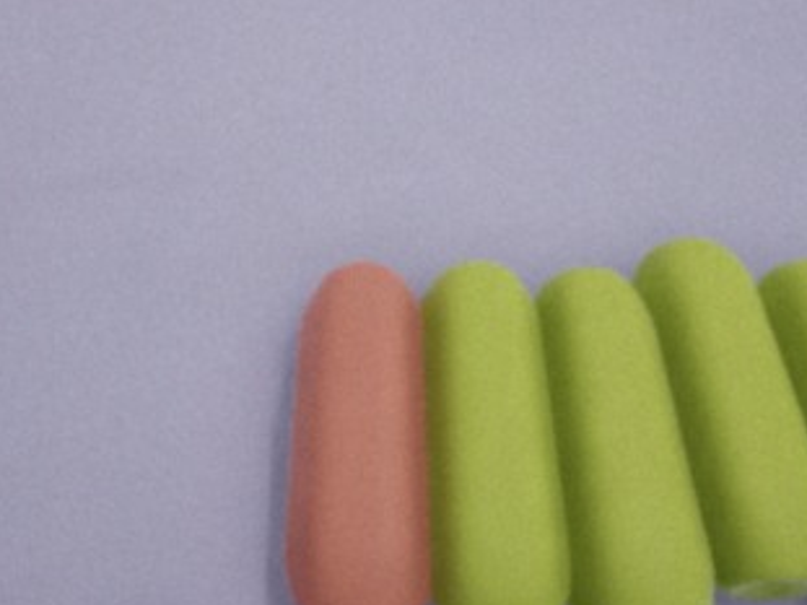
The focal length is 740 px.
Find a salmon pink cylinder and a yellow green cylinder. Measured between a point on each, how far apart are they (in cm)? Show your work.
Salmon pink cylinder: at (359, 370), depth ≈ 10.6 cm
Yellow green cylinder: at (764, 492), depth ≈ 9.5 cm
Gap across the image ≈ 5.4 cm
Depth gap = 10.6 - 9.5 = 1.1 cm
Straight-line distance = sqrt(gap across the image^2 + depth gap^2) = sqrt(5.4^2 + 1.1^2) = 5.5 cm
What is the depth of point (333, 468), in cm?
9.7
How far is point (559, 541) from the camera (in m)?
0.094
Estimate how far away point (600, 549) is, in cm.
9.3
